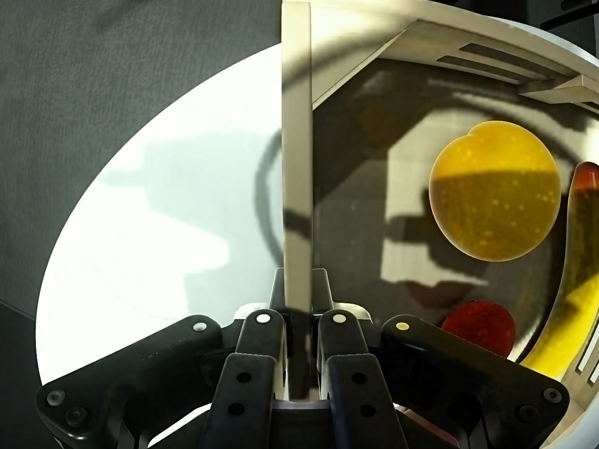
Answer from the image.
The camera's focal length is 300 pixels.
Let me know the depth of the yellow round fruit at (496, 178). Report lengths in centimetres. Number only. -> 8.7
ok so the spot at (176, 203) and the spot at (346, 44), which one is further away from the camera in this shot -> spot at (176, 203)
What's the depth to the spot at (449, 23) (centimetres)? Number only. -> 7.2
